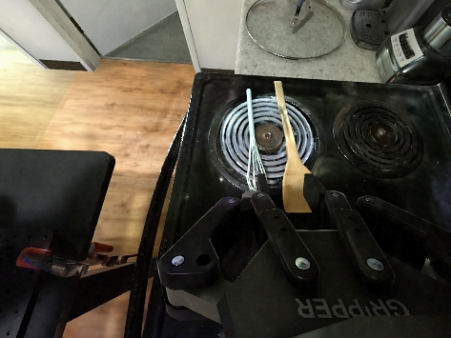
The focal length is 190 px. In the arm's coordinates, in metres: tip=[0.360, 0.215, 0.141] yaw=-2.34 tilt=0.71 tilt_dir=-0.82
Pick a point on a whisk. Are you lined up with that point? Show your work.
Whisk: at (251, 127)
Spot straight below the gripper: (261, 209)
Gap right in the picture: about -0.019 m
Gap up in the picture: about 0.154 m
Picture right, in the arm's axes = (cos(yaw), sin(yaw)) = (cos(-2.34), sin(-2.34)) = (-0.696, -0.718)
Picture up, in the arm's axes = (-sin(yaw), cos(yaw)) = (0.718, -0.696)
Move = gap right * picture right + gap up * picture up = -0.019 * (-0.696, -0.718) + 0.154 * (0.718, -0.696) = (0.124, -0.094) m
New position = tip + move = (0.360, 0.215) + (0.124, -0.094) = (0.484, 0.121) m
Length of the move = sqrt(0.124^2 + (-0.094)^2) = 0.156 m
Lined up (within 0.02 m)? 0.156 >= 0.02, so no
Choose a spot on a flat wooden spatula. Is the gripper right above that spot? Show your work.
Flat wooden spatula: at (294, 177)
Spot straight below the gripper: (261, 209)
Gap right in the picture: about 0.060 m
Gap up in the picture: about 0.055 m
Picture right, in the arm's axes = (cos(yaw), sin(yaw)) = (cos(-2.34), sin(-2.34)) = (-0.696, -0.718)
Picture up, in the arm's axes = (-sin(yaw), cos(yaw)) = (0.718, -0.696)
Move = gap right * picture right + gap up * picture up = 0.060 * (-0.696, -0.718) + 0.055 * (0.718, -0.696) = (-0.002, -0.081) m
New position = tip + move = (0.360, 0.215) + (-0.002, -0.081) = (0.358, 0.134) m
Length of the move = sqrt((-0.002)^2 + (-0.081)^2) = 0.081 m
Lined up (within 0.02 m)? 0.081 >= 0.02, so no
